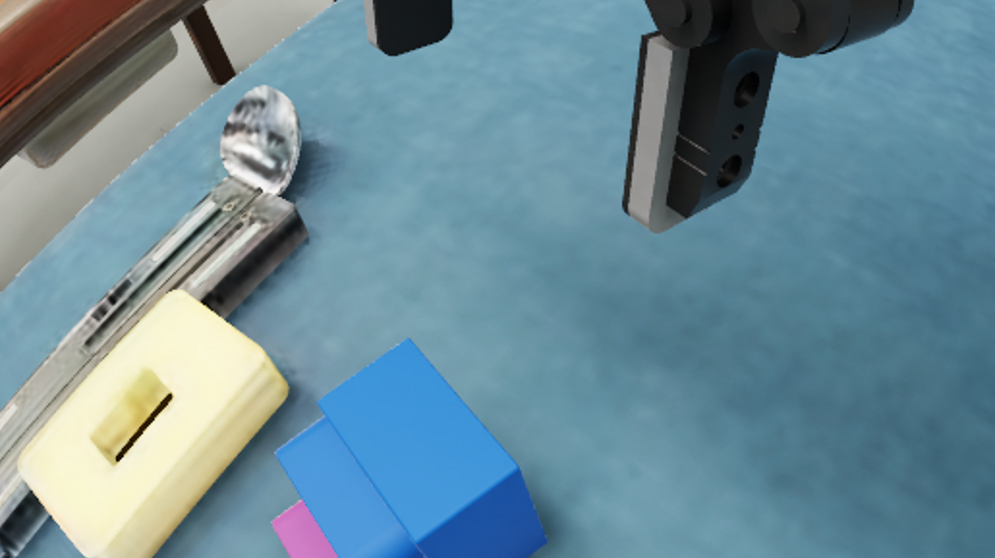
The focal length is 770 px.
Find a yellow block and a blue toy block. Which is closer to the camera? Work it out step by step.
Yellow block: pixel (190, 363), depth ≈ 29.6 cm
Blue toy block: pixel (414, 433), depth ≈ 22.7 cm
Comparison: 22.7 < 29.6
Closer: blue toy block
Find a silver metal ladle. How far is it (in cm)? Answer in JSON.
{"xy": [259, 118], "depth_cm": 41.0}
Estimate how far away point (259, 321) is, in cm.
34.8
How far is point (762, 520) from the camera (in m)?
0.263
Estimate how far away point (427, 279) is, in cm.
34.6
